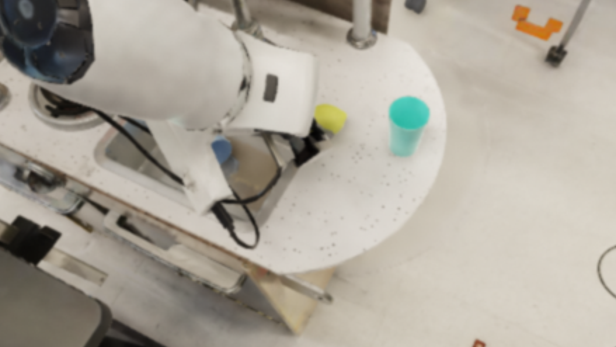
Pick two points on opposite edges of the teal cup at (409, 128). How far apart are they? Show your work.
Real size ~ 7.3 cm
Edges: (409, 95), (409, 155)
Apparent size = 155 - 95 = 60 px
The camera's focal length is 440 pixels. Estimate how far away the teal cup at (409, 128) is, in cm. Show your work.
Distance from the camera = focal length * real size / apparent size = 440 * 7.3 / 60 = 53.5 cm
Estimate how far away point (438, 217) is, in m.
1.15
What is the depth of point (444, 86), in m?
1.31
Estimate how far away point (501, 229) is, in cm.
114.0
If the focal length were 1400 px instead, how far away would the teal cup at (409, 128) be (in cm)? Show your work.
Distance from the camera = focal length * real size / apparent size = 1400 * 7.3 / 60 = 170.3 cm
